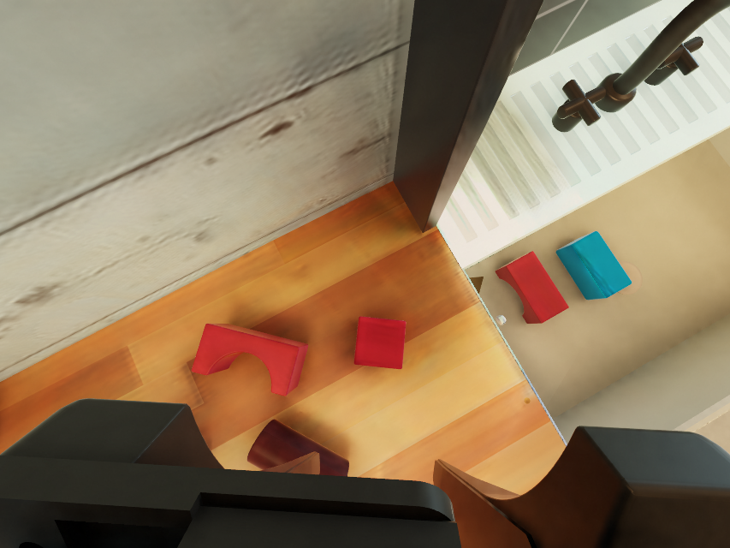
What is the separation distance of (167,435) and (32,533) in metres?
0.01

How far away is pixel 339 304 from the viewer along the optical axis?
0.23 m

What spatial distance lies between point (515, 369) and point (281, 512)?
215mm

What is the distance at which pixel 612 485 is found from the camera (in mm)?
41

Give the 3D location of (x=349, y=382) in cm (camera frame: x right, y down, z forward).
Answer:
(-1.0, 7.4, 21.8)

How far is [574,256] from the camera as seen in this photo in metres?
0.29

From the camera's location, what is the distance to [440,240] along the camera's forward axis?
23.1 cm

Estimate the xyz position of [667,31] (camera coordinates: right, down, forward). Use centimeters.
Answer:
(18.2, -14.5, 18.7)

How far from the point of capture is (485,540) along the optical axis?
0.08m

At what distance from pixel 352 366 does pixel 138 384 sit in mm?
146

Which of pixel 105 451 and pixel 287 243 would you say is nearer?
pixel 105 451

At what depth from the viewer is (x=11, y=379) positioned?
22.5 cm

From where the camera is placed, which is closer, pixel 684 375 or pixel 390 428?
pixel 390 428

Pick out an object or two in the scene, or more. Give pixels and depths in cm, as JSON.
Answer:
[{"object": "red cube", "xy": [382, 343], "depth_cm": 19.1}, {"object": "blue block", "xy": [586, 268], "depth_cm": 28.8}, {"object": "red arch block", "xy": [210, 355], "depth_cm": 19.4}, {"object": "red rectangular block", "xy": [542, 304], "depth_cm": 28.3}]

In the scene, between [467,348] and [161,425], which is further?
[467,348]

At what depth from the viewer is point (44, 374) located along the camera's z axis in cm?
22.5

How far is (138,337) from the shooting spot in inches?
8.94

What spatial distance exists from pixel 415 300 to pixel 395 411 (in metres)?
0.07
